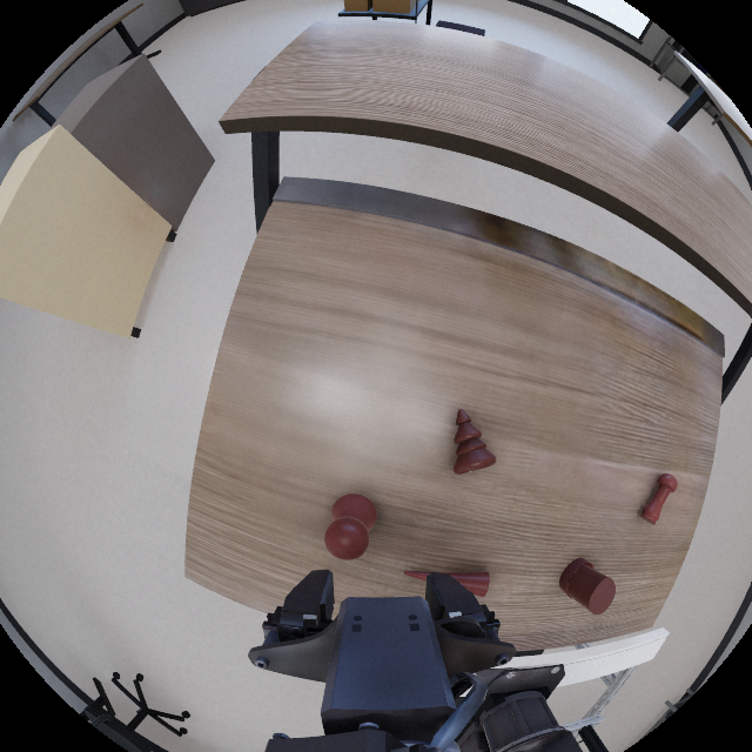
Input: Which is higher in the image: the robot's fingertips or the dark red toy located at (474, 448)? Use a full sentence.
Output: The dark red toy located at (474, 448) is higher in the image.
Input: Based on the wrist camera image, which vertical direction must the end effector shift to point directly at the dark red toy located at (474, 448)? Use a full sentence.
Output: The gripper, to aim squarely at the dark red toy located at (474, 448), must move in the image up.
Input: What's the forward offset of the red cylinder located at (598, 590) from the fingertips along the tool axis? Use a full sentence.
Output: To be level with the red cylinder located at (598, 590), the gripper must still advance 4.2 centimeters.
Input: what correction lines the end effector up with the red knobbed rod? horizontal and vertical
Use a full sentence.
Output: The sideways and vertical offset from the gripper's axis to the red knobbed rod is 31.1 centimeters right and 0.4 centimeters up.
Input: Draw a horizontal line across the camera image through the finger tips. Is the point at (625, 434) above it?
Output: Yes.
